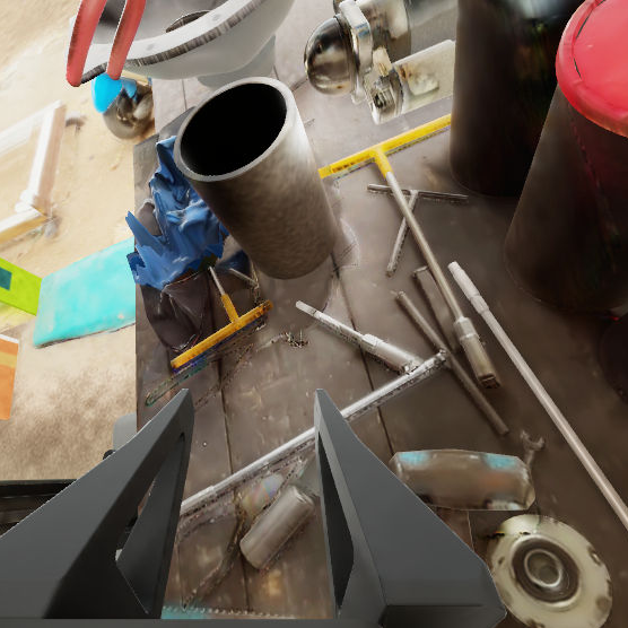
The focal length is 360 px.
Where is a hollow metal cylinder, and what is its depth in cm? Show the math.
Pixel: (227, 146)
Endpoints: (220, 88), (285, 279)
Apparent span = √((285 - 220)² + (279 - 88)²) = 202 px
Real span ≈ 16.4 cm
Distance from the camera = focal length · real span / apparent span = 360 · 16.4 / 202 = 29.2 cm
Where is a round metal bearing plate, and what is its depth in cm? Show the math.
Pixel: (565, 604)
Endpoints: (512, 613), (586, 540)
Apparent span = √((586 - 512)² + (613 - 540)²) = 104 px
Real span ≈ 6.3 cm
Distance from the camera = focal length · real span / apparent span = 360 · 6.3 / 104 = 21.8 cm
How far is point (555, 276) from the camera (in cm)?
24.5
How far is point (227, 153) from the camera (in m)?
0.316
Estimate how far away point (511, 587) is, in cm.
22.4
